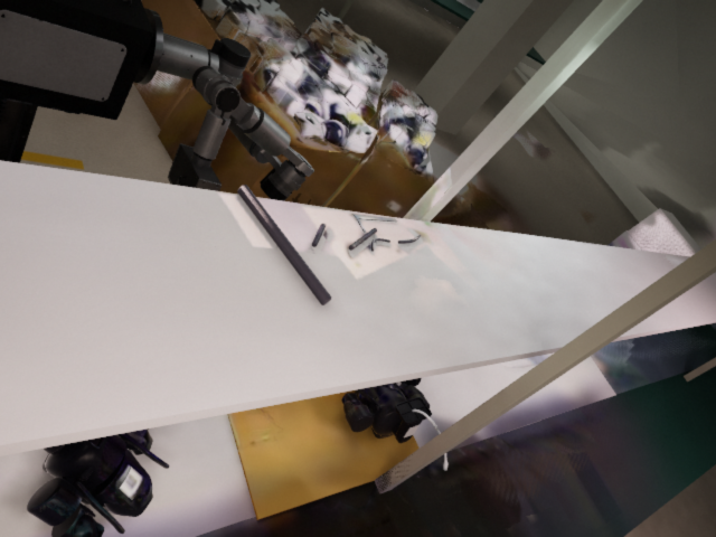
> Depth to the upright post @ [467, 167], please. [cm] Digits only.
111.3
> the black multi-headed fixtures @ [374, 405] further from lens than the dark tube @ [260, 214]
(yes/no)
Yes
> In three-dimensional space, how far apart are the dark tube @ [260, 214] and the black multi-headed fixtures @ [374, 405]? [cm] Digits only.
63.5
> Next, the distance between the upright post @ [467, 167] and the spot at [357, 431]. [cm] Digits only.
64.6
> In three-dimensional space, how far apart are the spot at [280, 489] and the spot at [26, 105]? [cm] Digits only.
111.9
